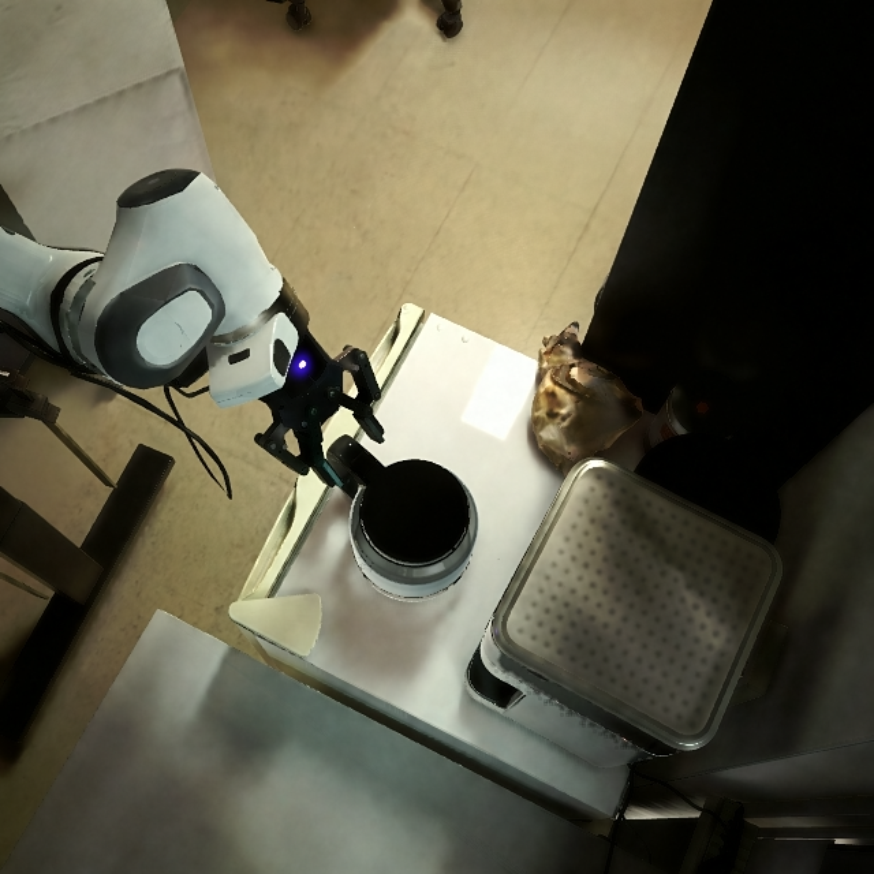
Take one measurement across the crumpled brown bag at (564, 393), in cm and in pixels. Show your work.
Real span: about 14.6 cm
Edges: (538, 360), (608, 446)
Span in the image = sqrt((608 - 538)^2 + (446 - 360)^2) = 111 px
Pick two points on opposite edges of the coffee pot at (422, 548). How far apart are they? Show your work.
Real span: about 14.1 cm
Edges: (349, 527), (470, 493)
Span in the image = sqrt((470 - 349)^2 + (527 - 493)^2) = 126 px
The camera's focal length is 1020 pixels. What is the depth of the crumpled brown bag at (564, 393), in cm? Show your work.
Depth = focal length * real span / span in the image = 1020 * 14.6 / 111 = 134.2 cm
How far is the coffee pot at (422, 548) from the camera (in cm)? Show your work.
Depth = focal length * real span / span in the image = 1020 * 14.1 / 126 = 114.1 cm
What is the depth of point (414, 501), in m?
1.111
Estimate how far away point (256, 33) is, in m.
2.566
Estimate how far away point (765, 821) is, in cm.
109.6
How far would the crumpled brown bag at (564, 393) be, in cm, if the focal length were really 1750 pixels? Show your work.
Depth = focal length * real span / span in the image = 1750 * 14.6 / 111 = 230.2 cm
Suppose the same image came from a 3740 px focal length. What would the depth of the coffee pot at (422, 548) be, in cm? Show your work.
Depth = focal length * real span / span in the image = 3740 * 14.1 / 126 = 418.5 cm
